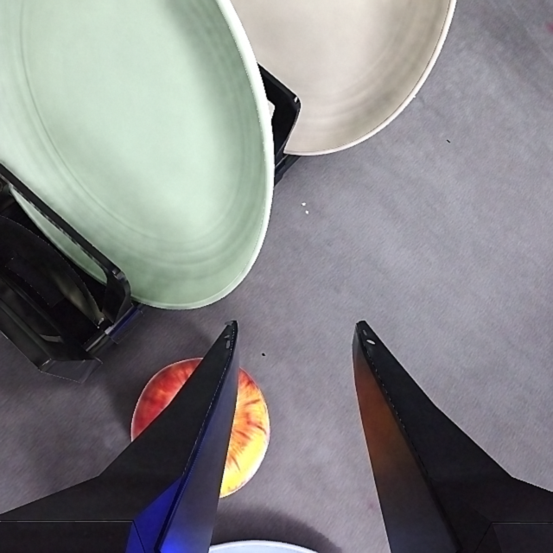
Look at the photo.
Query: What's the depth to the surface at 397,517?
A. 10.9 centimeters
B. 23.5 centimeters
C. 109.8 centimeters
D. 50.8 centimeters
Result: A
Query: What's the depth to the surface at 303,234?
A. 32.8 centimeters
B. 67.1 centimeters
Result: A
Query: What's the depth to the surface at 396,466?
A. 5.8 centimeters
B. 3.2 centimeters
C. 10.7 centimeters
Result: C
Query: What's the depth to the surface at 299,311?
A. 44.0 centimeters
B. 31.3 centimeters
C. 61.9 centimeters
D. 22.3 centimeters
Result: B
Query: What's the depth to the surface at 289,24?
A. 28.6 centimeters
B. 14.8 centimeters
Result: A
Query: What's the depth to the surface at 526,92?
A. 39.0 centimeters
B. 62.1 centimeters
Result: A
